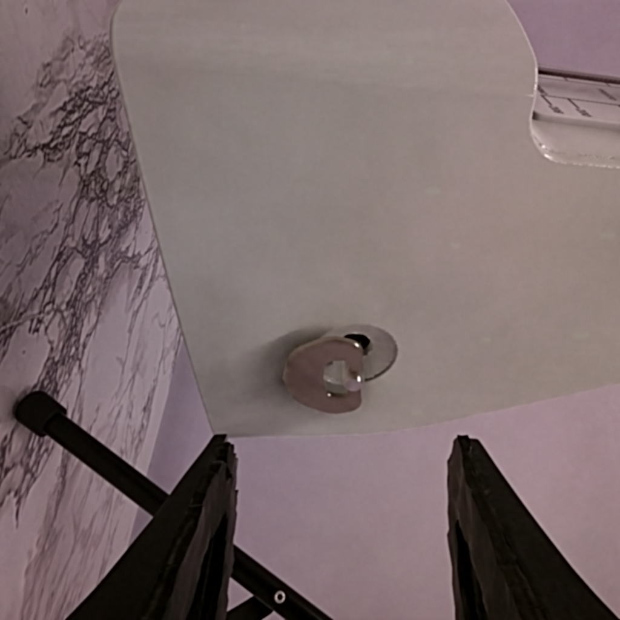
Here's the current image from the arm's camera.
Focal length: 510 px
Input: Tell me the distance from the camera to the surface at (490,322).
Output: 108 mm.
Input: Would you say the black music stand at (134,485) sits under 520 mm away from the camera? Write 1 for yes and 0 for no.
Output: 1
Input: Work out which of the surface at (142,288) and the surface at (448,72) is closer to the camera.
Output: The surface at (448,72).
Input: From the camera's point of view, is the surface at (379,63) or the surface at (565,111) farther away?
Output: The surface at (565,111).
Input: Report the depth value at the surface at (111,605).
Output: 61 mm.
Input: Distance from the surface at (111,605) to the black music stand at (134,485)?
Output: 203 mm.
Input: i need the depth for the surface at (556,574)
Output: 63 mm.
